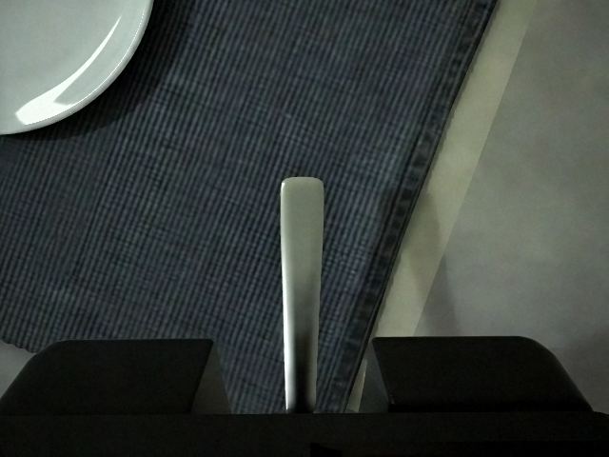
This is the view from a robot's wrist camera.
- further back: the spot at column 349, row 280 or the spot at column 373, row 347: The spot at column 349, row 280
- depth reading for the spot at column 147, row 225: 0.21 m
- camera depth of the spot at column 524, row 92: 0.21 m
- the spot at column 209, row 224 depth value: 0.21 m
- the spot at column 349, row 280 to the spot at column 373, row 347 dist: 0.15 m
